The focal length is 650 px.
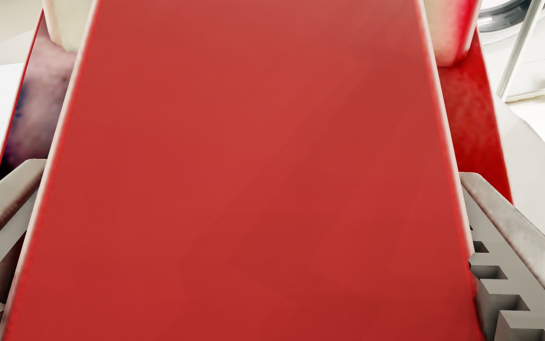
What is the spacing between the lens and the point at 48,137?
130mm

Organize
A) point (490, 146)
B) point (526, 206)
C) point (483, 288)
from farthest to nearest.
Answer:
point (526, 206), point (490, 146), point (483, 288)

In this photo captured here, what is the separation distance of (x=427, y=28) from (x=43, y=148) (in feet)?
0.293

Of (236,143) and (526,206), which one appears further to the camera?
(526,206)

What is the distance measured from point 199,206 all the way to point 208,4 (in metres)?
0.024

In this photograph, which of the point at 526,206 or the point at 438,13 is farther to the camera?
the point at 526,206

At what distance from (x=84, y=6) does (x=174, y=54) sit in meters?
0.084

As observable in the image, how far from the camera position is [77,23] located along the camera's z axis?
137 millimetres

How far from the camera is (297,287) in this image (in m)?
0.045

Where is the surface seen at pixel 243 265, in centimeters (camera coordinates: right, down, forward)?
(-0.2, 0.7, 4.6)

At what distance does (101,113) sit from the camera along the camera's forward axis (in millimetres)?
54

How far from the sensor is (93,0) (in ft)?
0.211

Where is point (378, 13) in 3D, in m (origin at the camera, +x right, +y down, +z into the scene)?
(0.010, -0.015, 0.063)

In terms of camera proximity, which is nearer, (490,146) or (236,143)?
(236,143)

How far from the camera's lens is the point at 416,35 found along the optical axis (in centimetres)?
6.2

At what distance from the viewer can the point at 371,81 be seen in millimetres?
58

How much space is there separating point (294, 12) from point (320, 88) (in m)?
0.010

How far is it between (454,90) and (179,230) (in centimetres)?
10.6

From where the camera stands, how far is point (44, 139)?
13.0 cm

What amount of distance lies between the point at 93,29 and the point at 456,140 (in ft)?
0.301

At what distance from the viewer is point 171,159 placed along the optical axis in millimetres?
51

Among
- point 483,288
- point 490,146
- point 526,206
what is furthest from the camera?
point 526,206

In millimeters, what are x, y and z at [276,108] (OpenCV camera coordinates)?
(0, -5, 55)
